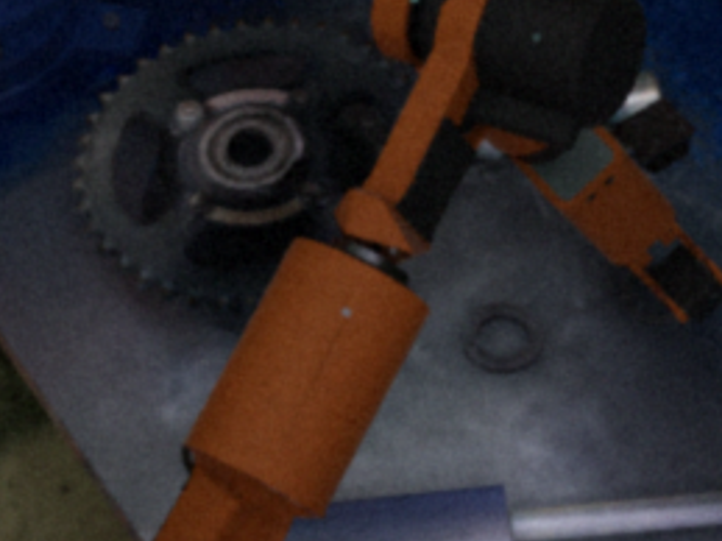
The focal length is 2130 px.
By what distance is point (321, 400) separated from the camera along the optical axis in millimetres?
785

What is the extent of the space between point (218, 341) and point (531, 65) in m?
0.40

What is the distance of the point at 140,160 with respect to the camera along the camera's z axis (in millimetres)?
1236

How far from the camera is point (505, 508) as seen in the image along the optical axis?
41.21 inches

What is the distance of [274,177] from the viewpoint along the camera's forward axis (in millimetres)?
1119

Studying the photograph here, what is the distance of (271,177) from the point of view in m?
1.12

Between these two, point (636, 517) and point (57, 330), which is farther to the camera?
point (57, 330)

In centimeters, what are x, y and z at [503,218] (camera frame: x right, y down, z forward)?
(7.9, -2.9, 119.0)

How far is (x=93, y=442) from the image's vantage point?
3.706 ft

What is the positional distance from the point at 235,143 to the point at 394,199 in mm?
346

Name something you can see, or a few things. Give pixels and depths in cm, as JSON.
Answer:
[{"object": "black sprocket", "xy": [241, 227], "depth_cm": 111.3}]

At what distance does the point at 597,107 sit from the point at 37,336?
457 millimetres

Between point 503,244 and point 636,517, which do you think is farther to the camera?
point 503,244

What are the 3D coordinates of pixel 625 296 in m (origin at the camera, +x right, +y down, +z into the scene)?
(0.143, 0.014, 1.150)

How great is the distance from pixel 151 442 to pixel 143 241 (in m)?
0.11

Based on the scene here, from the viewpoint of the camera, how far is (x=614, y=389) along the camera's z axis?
112.2cm

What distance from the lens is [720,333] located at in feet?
3.73
